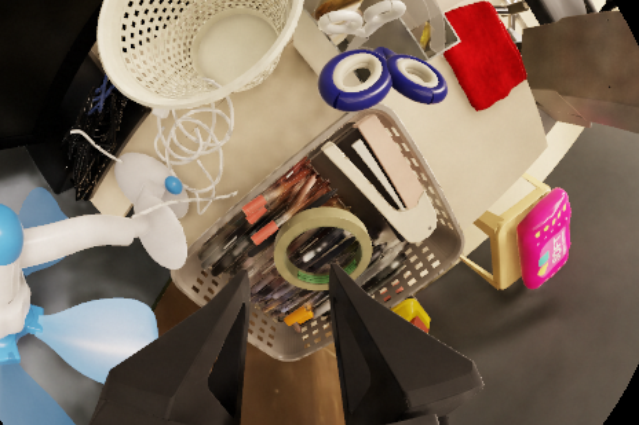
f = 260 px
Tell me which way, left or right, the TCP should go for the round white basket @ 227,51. Left
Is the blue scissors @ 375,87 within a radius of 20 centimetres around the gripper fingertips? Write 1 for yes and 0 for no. 1
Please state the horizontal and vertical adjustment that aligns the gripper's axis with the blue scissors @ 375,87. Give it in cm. Right by 4.2 centimetres and up by 7.9 centimetres
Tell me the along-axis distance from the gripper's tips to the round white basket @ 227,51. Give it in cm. About 21.6 centimetres
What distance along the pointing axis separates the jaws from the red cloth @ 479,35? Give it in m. About 0.208 metres
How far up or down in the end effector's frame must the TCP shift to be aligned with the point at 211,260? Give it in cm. Down by 11.0 centimetres
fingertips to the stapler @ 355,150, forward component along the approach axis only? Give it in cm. About 14.2 centimetres
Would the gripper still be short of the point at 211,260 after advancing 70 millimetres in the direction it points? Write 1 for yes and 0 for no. 1
